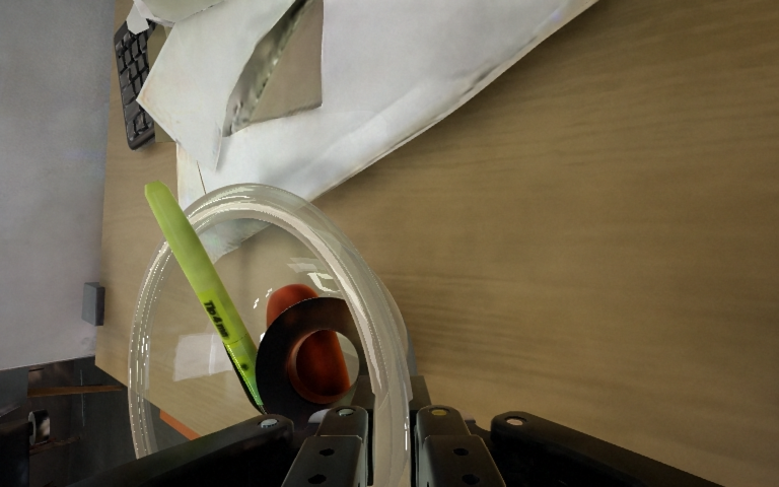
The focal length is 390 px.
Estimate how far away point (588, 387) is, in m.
0.168
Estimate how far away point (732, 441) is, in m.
0.140
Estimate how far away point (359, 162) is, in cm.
21.8
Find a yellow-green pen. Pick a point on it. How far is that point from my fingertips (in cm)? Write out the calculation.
Where the fingertips would meet: pixel (391, 405), depth ≈ 14.6 cm
Yellow-green pen: pixel (174, 222), depth ≈ 17.4 cm
Ahead = object depth − fingertip depth = 17.4 − 14.6 = 2.8 cm
Right of the fingertips ≈ -9.7 cm
Down from the fingertips ≈ -7.0 cm
Straight-line distance = √(ahead² + right² + down²) = √(2.8² + (-9.7)² + (-7.0)²) = 12.3 cm
